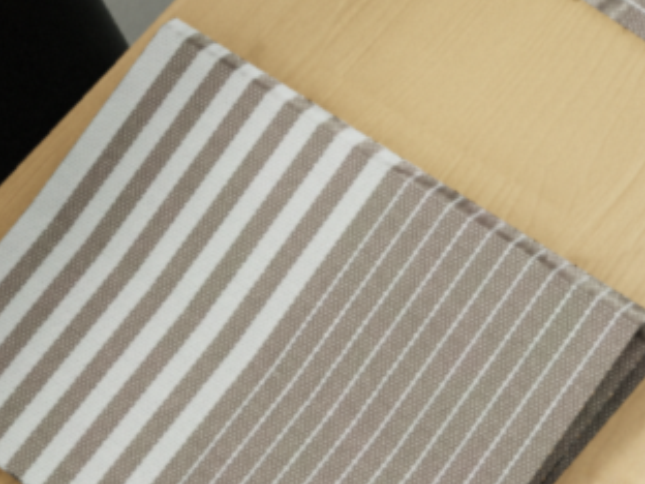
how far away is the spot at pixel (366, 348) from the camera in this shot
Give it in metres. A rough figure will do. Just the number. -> 1.6
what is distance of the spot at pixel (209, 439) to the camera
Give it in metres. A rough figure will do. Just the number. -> 1.6
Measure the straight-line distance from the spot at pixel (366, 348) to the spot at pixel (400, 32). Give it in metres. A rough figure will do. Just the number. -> 0.2
